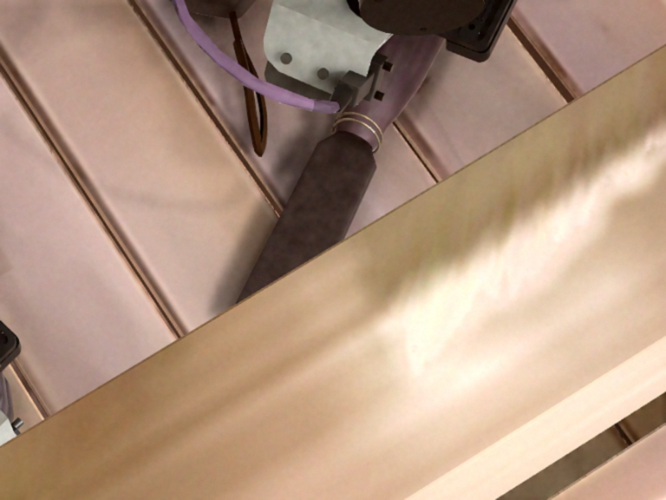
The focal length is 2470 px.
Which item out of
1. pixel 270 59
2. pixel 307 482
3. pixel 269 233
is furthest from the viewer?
pixel 269 233

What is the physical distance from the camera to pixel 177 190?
1308 millimetres

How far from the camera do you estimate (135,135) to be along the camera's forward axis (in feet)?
4.340

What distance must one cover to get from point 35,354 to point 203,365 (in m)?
0.508

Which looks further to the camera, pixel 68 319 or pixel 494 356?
pixel 68 319

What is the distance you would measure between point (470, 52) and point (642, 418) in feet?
0.663

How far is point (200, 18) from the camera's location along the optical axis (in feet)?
4.426

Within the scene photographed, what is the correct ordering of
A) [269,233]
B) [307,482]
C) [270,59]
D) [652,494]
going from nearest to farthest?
[307,482] < [652,494] < [270,59] < [269,233]

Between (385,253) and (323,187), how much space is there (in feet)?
1.605

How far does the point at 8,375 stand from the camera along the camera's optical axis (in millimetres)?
1272

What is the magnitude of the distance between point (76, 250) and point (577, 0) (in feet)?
0.990

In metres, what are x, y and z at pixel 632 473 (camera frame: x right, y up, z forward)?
(0.139, -0.103, 1.144)

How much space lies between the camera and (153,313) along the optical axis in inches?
50.40

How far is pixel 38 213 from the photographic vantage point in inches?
51.51

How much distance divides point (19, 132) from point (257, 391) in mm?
582

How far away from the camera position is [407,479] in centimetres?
76.0

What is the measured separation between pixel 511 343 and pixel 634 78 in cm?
10.1

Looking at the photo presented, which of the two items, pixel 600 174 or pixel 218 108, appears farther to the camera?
pixel 218 108

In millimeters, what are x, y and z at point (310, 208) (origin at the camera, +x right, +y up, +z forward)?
(-12, 21, 1275)

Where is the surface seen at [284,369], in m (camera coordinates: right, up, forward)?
(-0.015, -0.038, 0.778)

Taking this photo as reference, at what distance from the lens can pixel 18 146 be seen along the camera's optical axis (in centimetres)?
132.6

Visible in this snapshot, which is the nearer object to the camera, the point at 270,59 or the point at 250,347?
the point at 250,347

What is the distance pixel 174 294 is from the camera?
128.3cm
